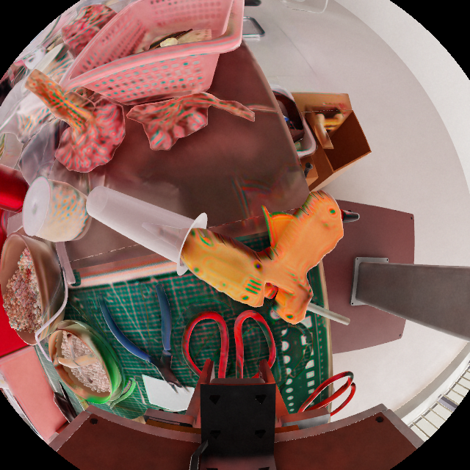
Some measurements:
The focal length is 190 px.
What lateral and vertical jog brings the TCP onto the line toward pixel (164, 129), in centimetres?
Left: 7.3 centimetres, then up: 22.3 centimetres.

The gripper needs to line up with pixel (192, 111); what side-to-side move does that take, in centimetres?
Left: 4.4 centimetres.

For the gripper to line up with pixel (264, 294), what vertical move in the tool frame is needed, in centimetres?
Up: 6.6 centimetres.

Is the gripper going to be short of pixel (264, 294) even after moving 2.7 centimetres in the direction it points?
No.

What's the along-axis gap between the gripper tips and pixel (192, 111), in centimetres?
Around 1.2 centimetres.

